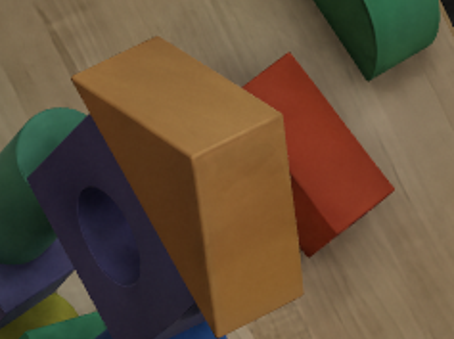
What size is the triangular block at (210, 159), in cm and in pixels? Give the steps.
Real span: about 10.2 cm
Edge pixels: (145, 42), (291, 301)
Span in the image = sqrt((291 - 145)^2 + (301 - 42)^2) = 297 px
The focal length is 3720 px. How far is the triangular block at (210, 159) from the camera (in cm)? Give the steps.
Depth = focal length * real span / span in the image = 3720 * 10.2 / 297 = 127.8 cm
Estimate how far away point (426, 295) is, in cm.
165.3
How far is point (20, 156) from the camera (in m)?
1.338
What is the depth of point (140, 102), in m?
1.245
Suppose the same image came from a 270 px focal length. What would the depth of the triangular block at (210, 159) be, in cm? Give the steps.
Depth = focal length * real span / span in the image = 270 * 10.2 / 297 = 9.3 cm
